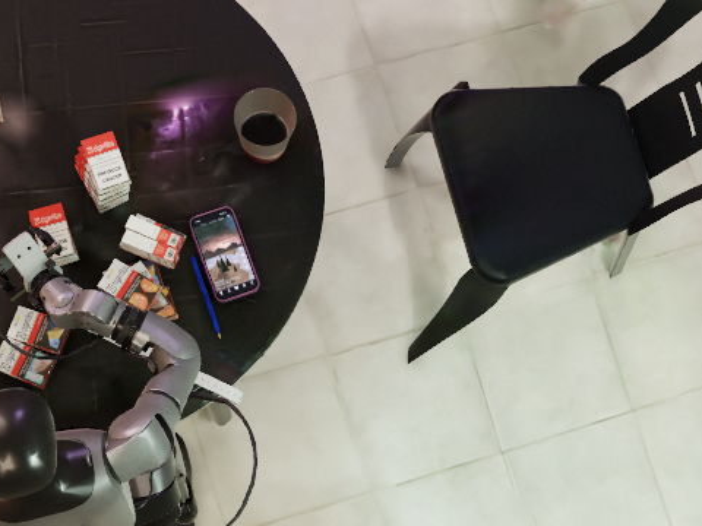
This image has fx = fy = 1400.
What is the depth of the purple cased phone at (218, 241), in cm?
246.2
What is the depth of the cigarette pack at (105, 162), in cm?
239.3
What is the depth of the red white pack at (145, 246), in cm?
232.5
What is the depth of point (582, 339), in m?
3.231
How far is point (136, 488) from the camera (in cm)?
235.5
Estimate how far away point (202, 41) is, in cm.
250.1
